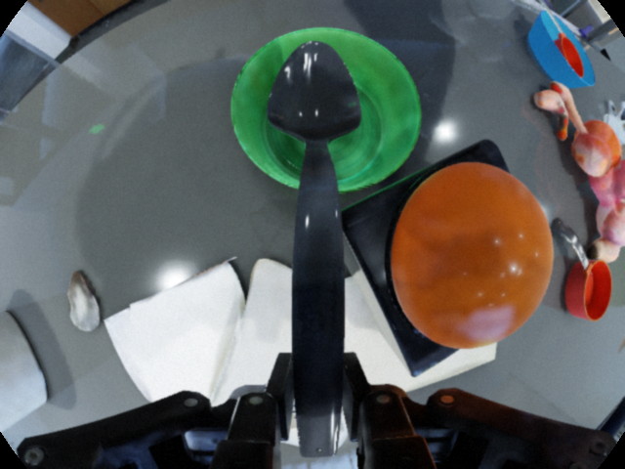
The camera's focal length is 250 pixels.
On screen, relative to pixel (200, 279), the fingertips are lower.
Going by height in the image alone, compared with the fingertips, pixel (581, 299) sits higher.
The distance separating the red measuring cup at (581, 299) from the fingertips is 300 millimetres.
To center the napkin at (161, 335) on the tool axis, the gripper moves 134 millimetres to the left and 23 millimetres down.
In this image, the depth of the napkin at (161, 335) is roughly 183 millimetres.
